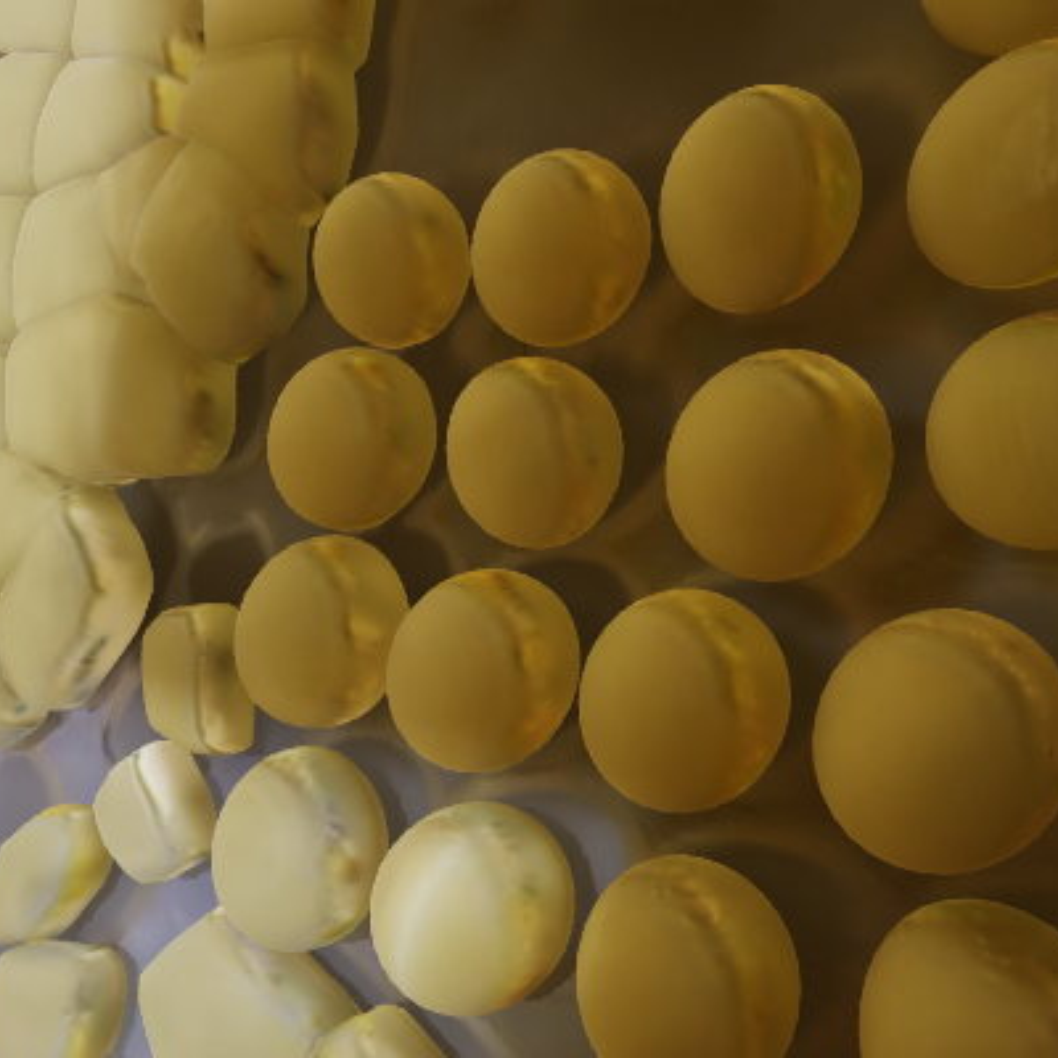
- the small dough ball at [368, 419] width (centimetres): 5
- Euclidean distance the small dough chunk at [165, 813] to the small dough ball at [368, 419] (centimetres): 13
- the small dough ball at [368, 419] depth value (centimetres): 23
